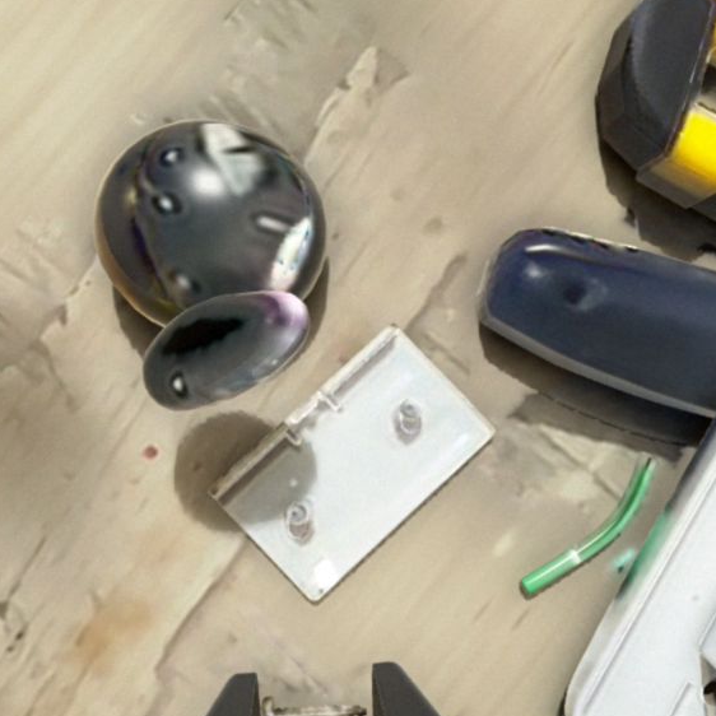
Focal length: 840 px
> Suppose you drive the end effector forward by 20 mm. Would you still come up short of the white blank cover at (321, 508)?
Yep.
> Suppose you drive the end effector forward by 60 mm. Would you still come up short of the dark blue tool handle?
Nope.
> Suppose you drive the end effector forward by 100 mm. Would you still come up short of the shiny dark rounded knob?
Nope.
